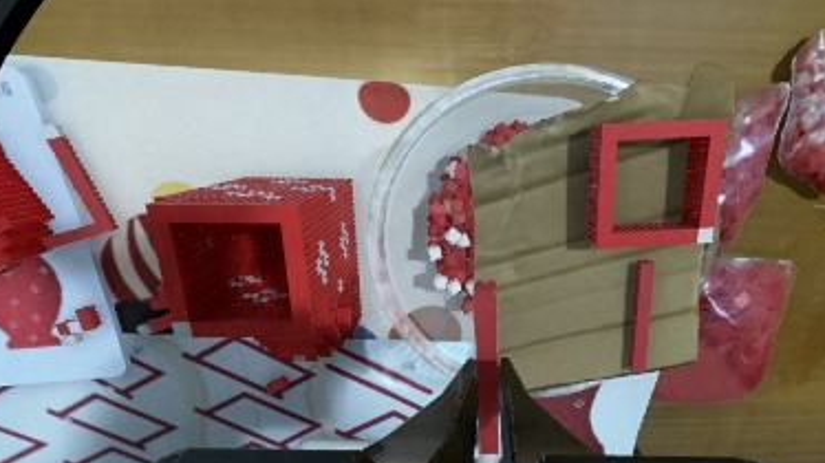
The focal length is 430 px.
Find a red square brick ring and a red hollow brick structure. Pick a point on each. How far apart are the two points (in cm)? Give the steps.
Red square brick ring: pixel (698, 179), depth ~ 20.1 cm
Red hollow brick structure: pixel (226, 263), depth ~ 22.1 cm
Gap in the image plane ~ 23.4 cm
Depth gap = 22.1 - 20.1 = 2.0 cm
Straight-line distance = sqrt(gap in the image plane**2 + depth gap**2) = sqrt(23.4**2 + 2.0**2) = 23.5 cm
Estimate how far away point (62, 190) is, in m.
0.246
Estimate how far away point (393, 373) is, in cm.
29.9
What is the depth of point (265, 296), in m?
0.206
